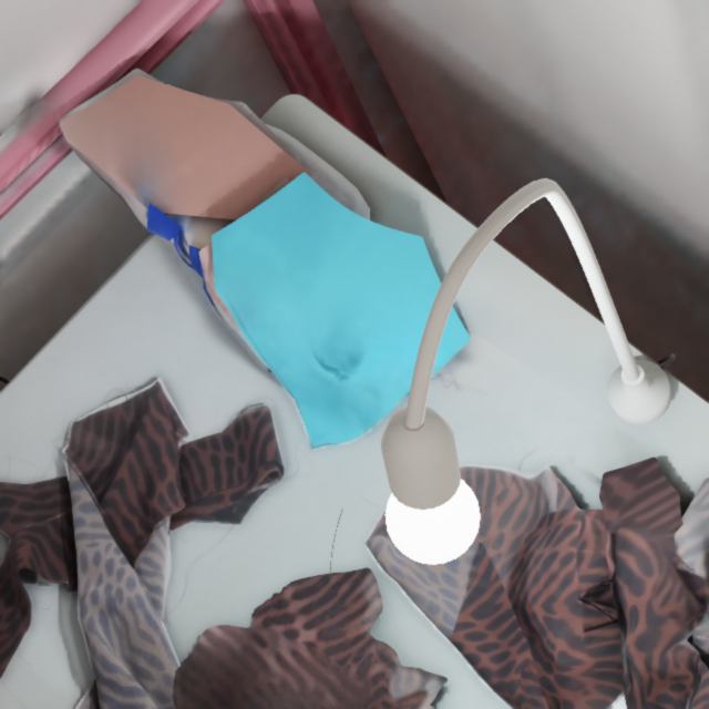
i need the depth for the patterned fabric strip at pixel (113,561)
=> ~1.61 metres
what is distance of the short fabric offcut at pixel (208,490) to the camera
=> ~1.62 metres
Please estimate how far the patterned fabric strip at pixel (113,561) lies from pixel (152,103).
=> ~0.36 metres
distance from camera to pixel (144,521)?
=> ~1.62 metres
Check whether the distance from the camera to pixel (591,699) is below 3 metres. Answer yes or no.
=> Yes
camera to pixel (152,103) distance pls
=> ~1.72 metres
